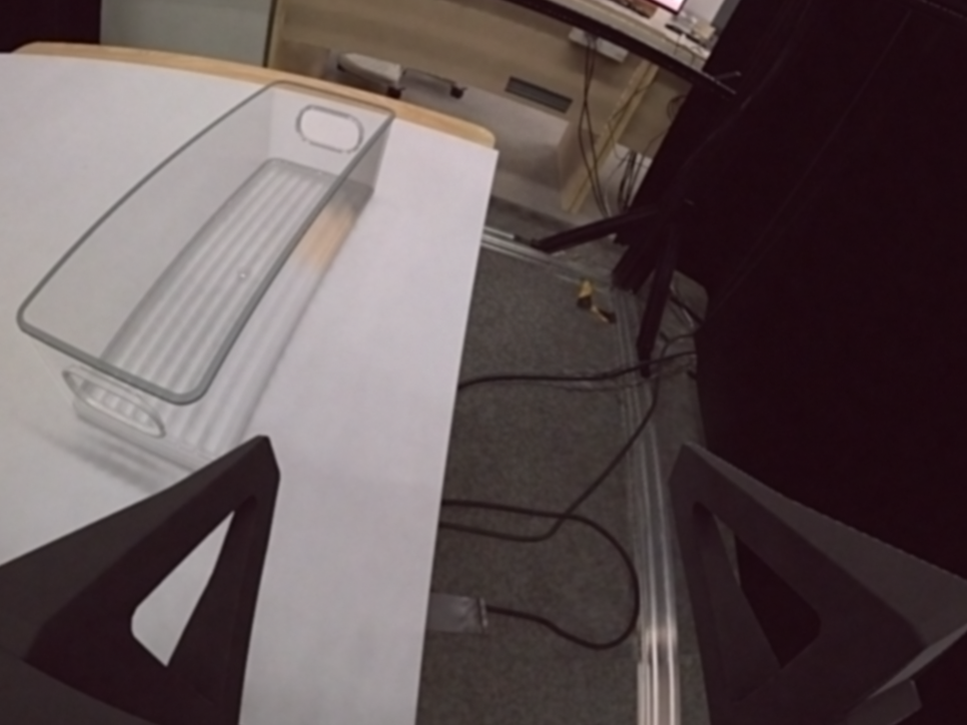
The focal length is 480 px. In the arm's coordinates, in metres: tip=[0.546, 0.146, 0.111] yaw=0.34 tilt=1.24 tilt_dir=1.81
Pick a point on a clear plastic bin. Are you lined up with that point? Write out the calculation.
Clear plastic bin: at (187, 366)
Going straight down, the gripper lands at: (396, 567)
Gap right in the image ≈ -0.121 m
Gap up in the image ≈ 0.080 m
Image right, in the arm's axes = (cos(yaw), sin(yaw)) = (cos(0.34), sin(0.34)) = (0.943, 0.333)
Image up, in the arm's axes = (-sin(yaw), cos(yaw)) = (-0.333, 0.943)
Move = gap right × image right + gap up × image up = -0.121 × (0.943, 0.333) + 0.080 × (-0.333, 0.943) = (-0.141, 0.035) m
Target = tip + move = (0.546, 0.146) + (-0.141, 0.035) = (0.405, 0.181) m
Distance to move = √((-0.141)² + 0.035²) = 0.145 m
Lined up (within 0.02 m)? 0.145 ≥ 0.02, so no
